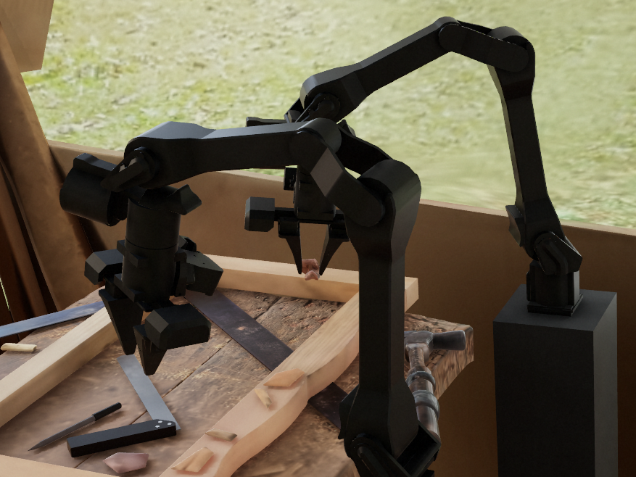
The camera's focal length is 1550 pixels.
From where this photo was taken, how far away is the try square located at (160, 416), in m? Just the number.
1.91
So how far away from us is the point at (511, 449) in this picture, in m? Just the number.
2.20
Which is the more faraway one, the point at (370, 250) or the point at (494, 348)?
point at (494, 348)
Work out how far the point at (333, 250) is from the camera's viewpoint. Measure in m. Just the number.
2.10
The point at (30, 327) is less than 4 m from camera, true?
Yes.
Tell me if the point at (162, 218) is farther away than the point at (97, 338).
No.
